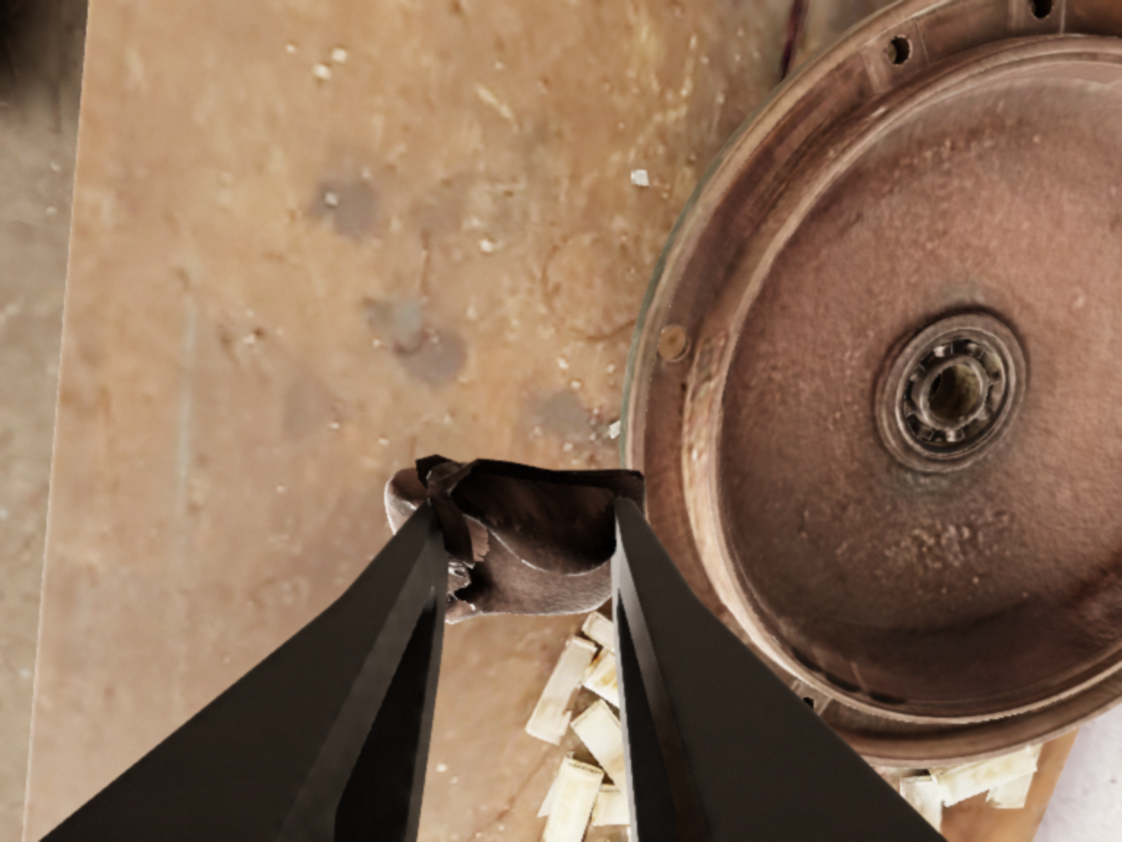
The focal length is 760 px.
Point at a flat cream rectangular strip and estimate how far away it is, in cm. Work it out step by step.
Position in the image: (576, 657)
Edges: (541, 739), (588, 641)
Size in pixels = √((588 - 541)² + (739 - 641)²) = 109 px
True size ≈ 3.4 cm
Depth = focal length · true size / size in pixels = 760 · 3.4 / 109 = 23.7 cm
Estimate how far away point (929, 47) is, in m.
0.17
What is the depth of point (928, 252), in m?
0.20
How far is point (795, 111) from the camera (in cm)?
16.3
